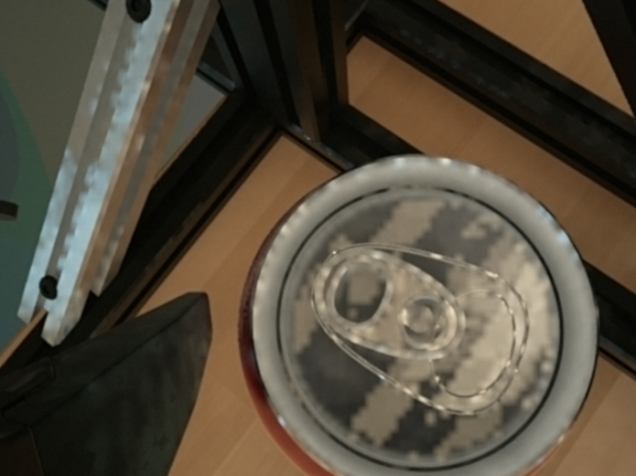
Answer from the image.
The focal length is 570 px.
[request] Can you tell me whether the spot at pixel (413, 92) or the dark red soda can at pixel (389, 288) is closer to the camera?
[reply] the dark red soda can at pixel (389, 288)
[request] Can you tell me whether the spot at pixel (418, 155) or the spot at pixel (576, 464) is closer to the camera?
[reply] the spot at pixel (418, 155)
[request] Can you tell me whether the spot at pixel (84, 250) or the spot at pixel (453, 95) is closer to the camera?
[reply] the spot at pixel (84, 250)
[request] Can you tell me whether the spot at pixel (284, 8) or the spot at pixel (215, 233) is closer to the camera?
[reply] the spot at pixel (284, 8)
[request] how far the dark red soda can at pixel (389, 288) from the spot at pixel (84, 250)
[mm]
[reply] 120 mm
[request] Quick check: how far is the spot at pixel (215, 233) from the spot at pixel (418, 155)? [mm]
[reply] 141 mm
